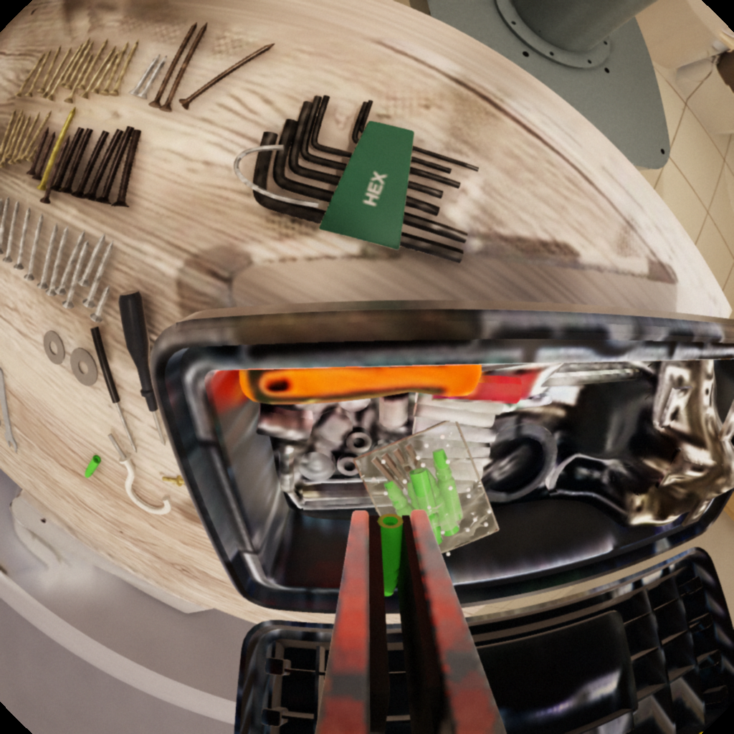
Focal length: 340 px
<question>How far is the metal cabinet hinge at <687, 478> laterally from where the fingertips are?
[1] right by 5 in
[2] left by 5 in</question>
<answer>1</answer>
<question>How far must I translate sideways so my jaws align with the small black screwdriver at <94, 335>?
[1] right by 6 in
[2] left by 6 in</question>
<answer>2</answer>
<question>Determine whether the black tool case at <263, 522> is positioned to the right of the gripper in the frame.
[1] Yes
[2] No</question>
<answer>2</answer>
<question>vertical distance from gripper axis to the small black screwdriver at <94, 335> (gripper frame)?
[1] down by 2 in
[2] up by 2 in</question>
<answer>2</answer>
